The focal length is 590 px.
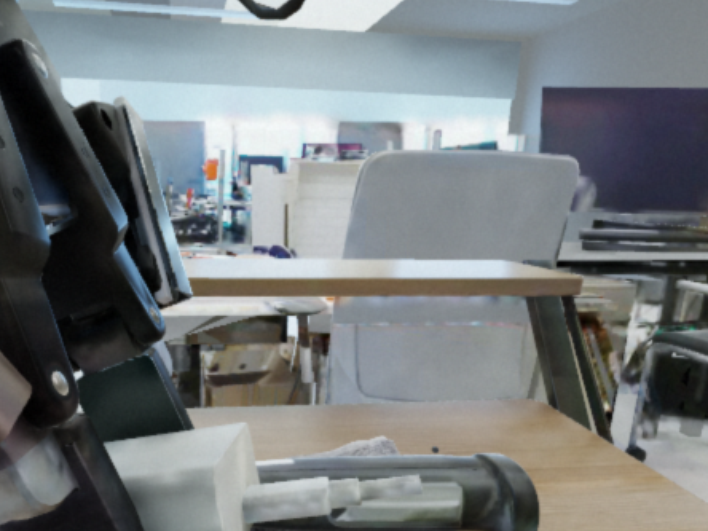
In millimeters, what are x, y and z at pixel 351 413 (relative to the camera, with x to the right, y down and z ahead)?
(-8, 139, 532)

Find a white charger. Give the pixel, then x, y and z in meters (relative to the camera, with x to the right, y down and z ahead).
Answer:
(216, 480), at (-0.025, 0.038, 0.097)

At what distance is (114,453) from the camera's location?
0.117 m

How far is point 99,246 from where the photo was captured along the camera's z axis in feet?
0.398

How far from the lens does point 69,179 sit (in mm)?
116

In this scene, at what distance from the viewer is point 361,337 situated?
124.4 cm

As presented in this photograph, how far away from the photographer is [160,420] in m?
0.130

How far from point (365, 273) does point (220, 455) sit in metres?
0.418

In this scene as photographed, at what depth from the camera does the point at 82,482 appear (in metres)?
0.087

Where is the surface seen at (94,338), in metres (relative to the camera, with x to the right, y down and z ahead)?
(-0.062, 0.018, 0.129)

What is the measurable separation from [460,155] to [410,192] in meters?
0.109

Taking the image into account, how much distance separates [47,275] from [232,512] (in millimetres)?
66

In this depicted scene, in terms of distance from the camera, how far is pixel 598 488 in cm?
42.5

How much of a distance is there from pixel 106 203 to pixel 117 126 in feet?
0.153

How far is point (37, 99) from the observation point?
0.364ft
